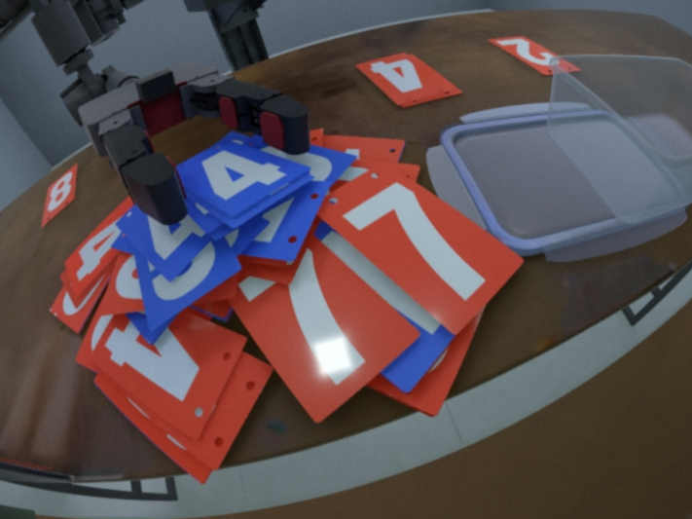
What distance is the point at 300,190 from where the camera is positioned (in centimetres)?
26.0

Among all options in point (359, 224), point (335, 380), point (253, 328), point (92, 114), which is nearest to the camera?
point (335, 380)

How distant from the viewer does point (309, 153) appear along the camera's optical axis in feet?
1.046

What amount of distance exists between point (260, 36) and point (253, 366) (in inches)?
46.40

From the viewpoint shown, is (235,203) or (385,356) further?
(235,203)

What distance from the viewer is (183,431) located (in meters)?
0.189

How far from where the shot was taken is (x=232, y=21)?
34.65 inches

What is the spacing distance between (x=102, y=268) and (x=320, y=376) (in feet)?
0.859

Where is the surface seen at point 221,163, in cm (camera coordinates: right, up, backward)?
(-11.7, 9.1, -30.2)

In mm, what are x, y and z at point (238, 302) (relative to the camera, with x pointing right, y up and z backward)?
(-74, -30, -231)

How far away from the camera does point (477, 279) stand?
0.207m

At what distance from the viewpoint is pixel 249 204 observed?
241 millimetres

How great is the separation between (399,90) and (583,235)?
0.267 metres

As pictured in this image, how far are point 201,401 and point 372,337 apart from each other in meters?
0.119

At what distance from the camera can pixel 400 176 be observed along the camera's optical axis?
269mm

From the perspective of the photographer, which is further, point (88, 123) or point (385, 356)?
point (88, 123)

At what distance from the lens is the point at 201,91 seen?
33.4 cm
